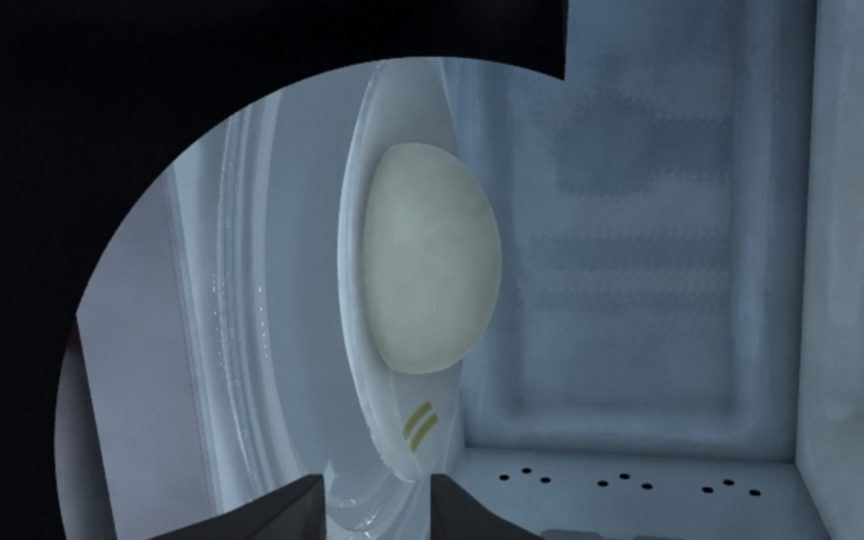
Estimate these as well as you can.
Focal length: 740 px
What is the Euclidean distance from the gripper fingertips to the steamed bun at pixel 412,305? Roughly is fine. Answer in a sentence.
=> The gap between the jaw tips and the steamed bun at pixel 412,305 is about 12cm.
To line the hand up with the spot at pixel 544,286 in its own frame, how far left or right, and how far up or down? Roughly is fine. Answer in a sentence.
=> To line the gripper up with the spot at pixel 544,286 in its own frame, it should move 7cm right and 4cm down.
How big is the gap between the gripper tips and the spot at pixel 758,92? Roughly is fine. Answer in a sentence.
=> The gap between the jaw tips and the spot at pixel 758,92 is about 31cm.
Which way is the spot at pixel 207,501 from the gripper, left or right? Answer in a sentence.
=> From the hand's current position, the spot at pixel 207,501 is to the left.
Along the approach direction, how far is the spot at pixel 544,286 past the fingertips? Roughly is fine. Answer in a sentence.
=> The remaining forward travel before the fingers are even with the spot at pixel 544,286 is 28cm.
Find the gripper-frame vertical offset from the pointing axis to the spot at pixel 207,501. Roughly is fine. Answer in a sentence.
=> The up/down move of the end effector in its own frame that lines it up with the spot at pixel 207,501 is 2cm down.
